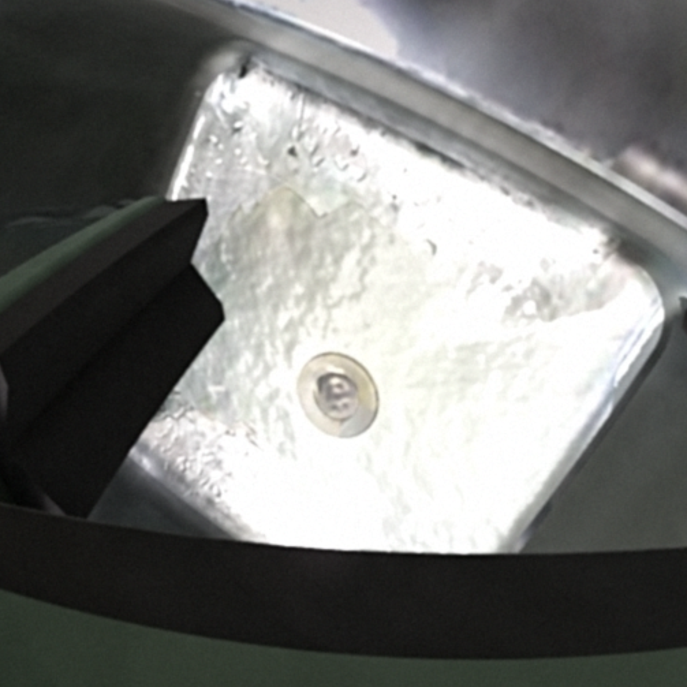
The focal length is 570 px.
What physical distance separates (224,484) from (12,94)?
43.6 cm

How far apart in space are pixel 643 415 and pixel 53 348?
16.21 inches

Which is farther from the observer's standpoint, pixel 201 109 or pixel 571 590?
pixel 201 109

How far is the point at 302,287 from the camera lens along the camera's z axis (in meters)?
0.519

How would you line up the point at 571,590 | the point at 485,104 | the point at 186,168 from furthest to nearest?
the point at 186,168 → the point at 485,104 → the point at 571,590

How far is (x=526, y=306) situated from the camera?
434 mm

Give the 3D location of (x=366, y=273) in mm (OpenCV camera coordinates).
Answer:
(19, -60, 488)

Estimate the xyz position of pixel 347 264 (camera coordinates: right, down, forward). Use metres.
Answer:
(0.003, -0.068, 0.493)

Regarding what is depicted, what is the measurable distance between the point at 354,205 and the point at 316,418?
0.203 m

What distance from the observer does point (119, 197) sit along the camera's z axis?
50.4 centimetres

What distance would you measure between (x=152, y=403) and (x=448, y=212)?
0.397 metres

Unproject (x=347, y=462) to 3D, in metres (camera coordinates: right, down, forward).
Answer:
(0.003, 0.114, 0.545)

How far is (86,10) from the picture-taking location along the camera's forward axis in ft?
1.084

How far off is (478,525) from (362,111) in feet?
1.226

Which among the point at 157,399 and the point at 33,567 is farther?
the point at 157,399

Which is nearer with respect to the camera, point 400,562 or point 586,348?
point 400,562

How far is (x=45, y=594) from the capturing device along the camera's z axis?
0.021m

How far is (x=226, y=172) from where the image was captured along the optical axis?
51.5cm

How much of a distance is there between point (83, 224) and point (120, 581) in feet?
1.734

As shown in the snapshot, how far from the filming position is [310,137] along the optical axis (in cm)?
47.0

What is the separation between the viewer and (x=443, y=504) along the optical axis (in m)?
0.508

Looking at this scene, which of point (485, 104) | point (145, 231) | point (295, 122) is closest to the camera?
point (145, 231)

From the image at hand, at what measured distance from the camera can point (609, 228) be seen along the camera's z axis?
368 millimetres
